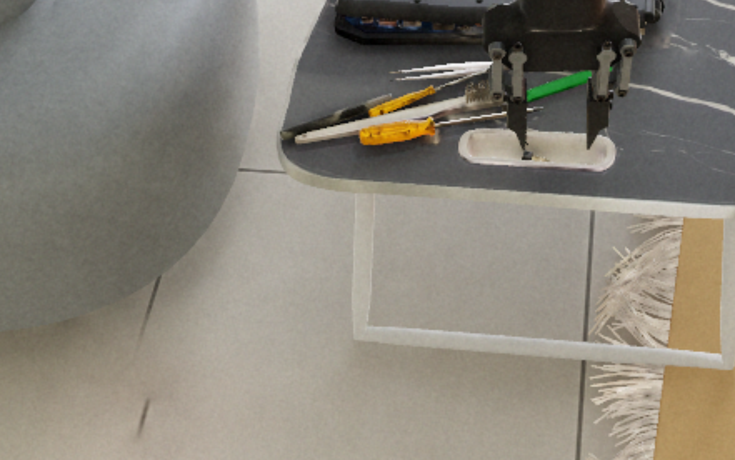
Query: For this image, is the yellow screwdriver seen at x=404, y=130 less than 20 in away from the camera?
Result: no
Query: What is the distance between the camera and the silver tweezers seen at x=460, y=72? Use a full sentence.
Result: The camera is separated from the silver tweezers seen at x=460, y=72 by 44.2 in.
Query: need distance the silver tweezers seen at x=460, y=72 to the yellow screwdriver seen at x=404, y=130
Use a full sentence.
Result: Measured in 3D, the distance from the silver tweezers seen at x=460, y=72 to the yellow screwdriver seen at x=404, y=130 is 3.3 in.
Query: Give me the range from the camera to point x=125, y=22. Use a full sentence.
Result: From the viewpoint of this photo, point x=125, y=22 is 47.9 in away.
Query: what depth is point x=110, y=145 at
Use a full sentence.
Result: Measured from the camera, point x=110, y=145 is 45.8 in away.
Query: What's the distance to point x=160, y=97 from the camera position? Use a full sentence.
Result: In camera coordinates, point x=160, y=97 has a depth of 46.9 in.
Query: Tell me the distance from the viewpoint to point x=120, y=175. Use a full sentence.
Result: The depth of point x=120, y=175 is 46.2 in.
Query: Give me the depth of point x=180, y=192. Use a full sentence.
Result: From where the picture was taken, point x=180, y=192 is about 48.9 in away.
